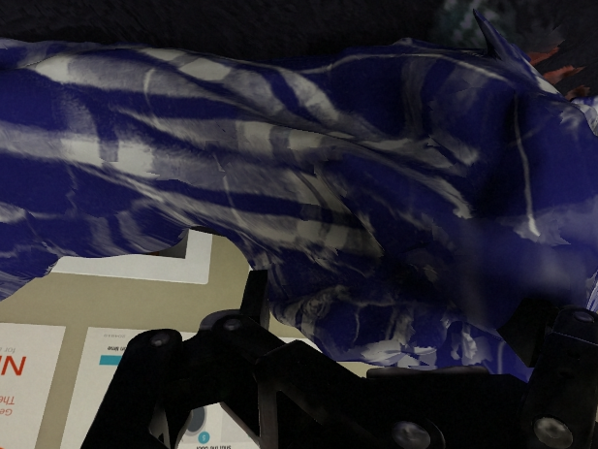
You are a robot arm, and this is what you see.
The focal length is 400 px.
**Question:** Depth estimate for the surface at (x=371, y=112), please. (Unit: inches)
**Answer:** 5.0in

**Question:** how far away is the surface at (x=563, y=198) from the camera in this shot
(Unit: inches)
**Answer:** 4.4in

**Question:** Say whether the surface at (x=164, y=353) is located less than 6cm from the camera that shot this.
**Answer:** nope

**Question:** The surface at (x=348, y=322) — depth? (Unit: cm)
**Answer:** 16.6cm

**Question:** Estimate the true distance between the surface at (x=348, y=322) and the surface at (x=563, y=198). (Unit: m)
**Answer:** 0.091m

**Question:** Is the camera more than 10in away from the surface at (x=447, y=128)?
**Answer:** nope

